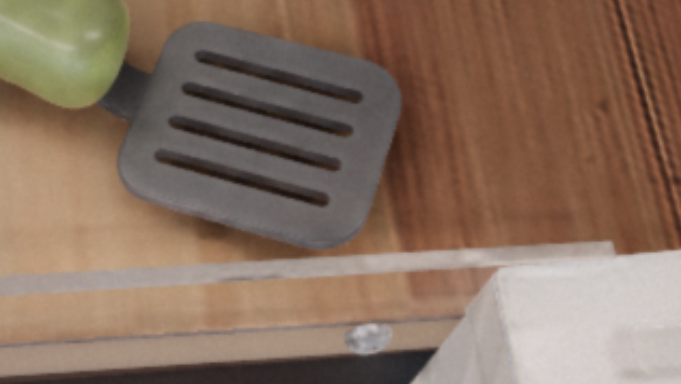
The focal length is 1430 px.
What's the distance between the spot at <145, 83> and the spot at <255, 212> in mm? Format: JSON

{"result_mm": 28}

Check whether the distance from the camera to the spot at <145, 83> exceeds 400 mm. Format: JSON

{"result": false}

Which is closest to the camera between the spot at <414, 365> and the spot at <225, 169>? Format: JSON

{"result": "spot at <225, 169>"}

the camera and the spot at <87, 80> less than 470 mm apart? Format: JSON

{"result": true}

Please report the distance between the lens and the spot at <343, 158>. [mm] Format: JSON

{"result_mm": 209}

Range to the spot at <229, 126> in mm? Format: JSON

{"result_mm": 210}

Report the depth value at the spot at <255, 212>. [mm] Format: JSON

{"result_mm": 203}

